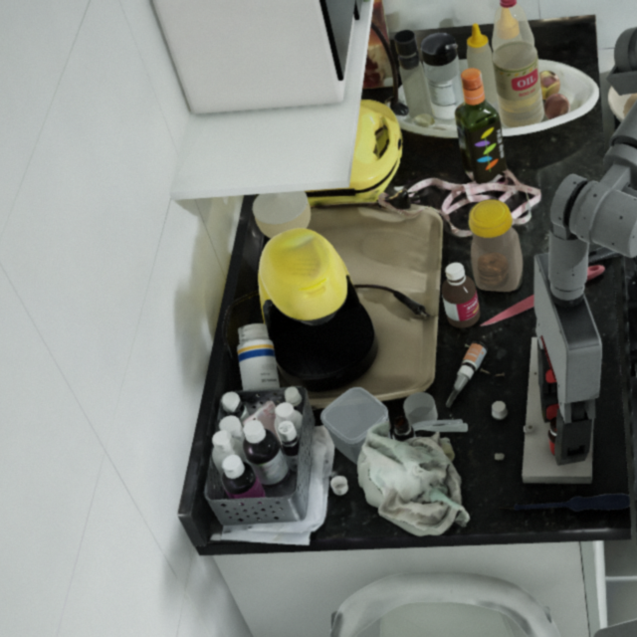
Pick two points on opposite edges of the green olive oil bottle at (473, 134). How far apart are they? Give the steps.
Physical size ≈ 8.0 cm
Endpoints: (457, 137), (501, 130)
Size in the image = √((501 − 457)² + (137 − 130)²) = 45 px
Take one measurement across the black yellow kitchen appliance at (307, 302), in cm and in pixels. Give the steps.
Physical size ≈ 26.1 cm
Endpoints: (280, 232), (341, 387)
Size in the image = √((341 − 280)² + (387 − 232)²) = 167 px
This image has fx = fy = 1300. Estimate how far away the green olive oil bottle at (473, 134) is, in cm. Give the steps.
Distance from the camera = focal length × physical size / size in the image = 1300 × 8.0 / 45 = 231.1 cm
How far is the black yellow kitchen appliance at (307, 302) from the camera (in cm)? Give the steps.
Distance from the camera = focal length × physical size / size in the image = 1300 × 26.1 / 167 = 203.2 cm
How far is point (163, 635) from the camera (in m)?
1.737
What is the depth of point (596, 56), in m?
2.488
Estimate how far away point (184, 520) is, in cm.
182.5
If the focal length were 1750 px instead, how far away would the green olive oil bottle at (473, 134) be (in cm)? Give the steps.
Distance from the camera = focal length × physical size / size in the image = 1750 × 8.0 / 45 = 311.1 cm
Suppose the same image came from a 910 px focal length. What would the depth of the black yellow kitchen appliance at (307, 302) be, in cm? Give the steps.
Distance from the camera = focal length × physical size / size in the image = 910 × 26.1 / 167 = 142.2 cm
